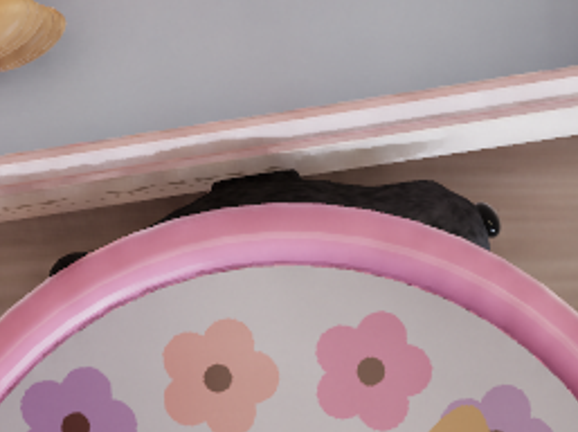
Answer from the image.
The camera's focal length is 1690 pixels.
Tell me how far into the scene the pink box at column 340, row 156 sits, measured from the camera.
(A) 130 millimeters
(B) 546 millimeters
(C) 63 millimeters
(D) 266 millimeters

D

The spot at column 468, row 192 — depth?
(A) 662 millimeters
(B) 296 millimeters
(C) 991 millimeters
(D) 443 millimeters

B

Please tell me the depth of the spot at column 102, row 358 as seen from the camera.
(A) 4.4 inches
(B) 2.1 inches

A

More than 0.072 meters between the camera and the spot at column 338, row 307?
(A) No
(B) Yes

B

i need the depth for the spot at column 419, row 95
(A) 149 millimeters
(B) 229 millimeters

B

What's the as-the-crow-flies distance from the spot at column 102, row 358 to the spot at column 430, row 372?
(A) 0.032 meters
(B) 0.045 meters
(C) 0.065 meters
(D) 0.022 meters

D

